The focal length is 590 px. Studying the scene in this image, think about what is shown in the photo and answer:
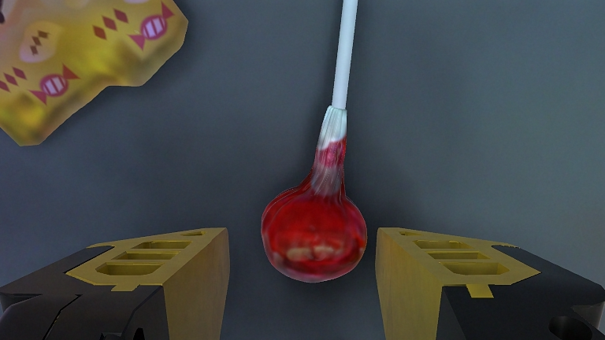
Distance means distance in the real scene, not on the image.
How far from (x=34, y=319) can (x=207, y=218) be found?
0.094m

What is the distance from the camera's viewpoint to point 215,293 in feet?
0.455

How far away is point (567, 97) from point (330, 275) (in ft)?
0.258

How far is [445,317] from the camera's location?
0.092 m

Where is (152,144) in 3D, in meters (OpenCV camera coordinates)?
(-0.041, -0.007, 0.162)

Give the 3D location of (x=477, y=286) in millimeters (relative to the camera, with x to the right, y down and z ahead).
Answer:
(28, 18, 93)

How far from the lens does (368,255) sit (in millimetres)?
177

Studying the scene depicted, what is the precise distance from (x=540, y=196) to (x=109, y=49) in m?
0.124

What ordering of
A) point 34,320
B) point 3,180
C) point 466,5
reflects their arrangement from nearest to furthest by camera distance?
point 34,320 → point 466,5 → point 3,180

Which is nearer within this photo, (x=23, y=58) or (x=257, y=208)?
(x=23, y=58)

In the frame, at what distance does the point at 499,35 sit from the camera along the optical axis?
0.148m

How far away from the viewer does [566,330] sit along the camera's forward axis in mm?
87

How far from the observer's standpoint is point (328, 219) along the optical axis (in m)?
0.145

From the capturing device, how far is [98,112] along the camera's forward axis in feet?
0.518

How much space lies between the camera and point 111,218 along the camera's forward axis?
0.172 m

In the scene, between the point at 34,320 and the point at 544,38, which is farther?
the point at 544,38
